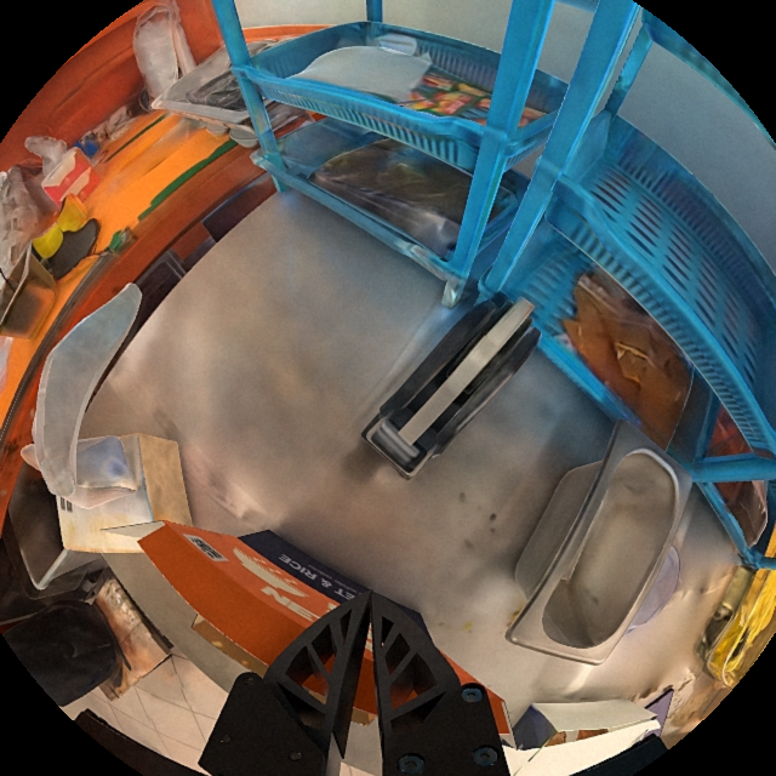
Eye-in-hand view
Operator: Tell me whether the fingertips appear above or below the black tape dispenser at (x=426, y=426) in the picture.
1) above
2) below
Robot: 2)
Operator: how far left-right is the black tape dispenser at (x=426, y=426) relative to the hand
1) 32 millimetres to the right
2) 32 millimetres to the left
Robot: 1)
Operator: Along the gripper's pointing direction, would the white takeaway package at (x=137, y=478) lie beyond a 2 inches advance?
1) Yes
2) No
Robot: 1)
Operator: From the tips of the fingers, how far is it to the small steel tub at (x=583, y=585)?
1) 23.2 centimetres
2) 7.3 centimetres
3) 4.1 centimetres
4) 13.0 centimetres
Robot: 1)
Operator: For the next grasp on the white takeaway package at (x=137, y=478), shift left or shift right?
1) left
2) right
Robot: 1)
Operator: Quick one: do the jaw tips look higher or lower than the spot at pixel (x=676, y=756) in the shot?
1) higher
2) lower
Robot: 1)
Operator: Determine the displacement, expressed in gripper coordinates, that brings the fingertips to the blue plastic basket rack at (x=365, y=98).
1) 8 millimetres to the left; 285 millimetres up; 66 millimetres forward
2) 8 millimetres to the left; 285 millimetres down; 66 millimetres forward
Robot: 1)
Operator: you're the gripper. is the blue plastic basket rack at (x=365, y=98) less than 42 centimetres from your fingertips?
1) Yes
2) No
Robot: 1)
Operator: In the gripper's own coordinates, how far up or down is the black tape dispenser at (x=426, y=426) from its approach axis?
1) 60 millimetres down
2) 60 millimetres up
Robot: 2)
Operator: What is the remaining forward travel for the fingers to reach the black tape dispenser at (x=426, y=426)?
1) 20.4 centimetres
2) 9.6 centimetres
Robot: 2)
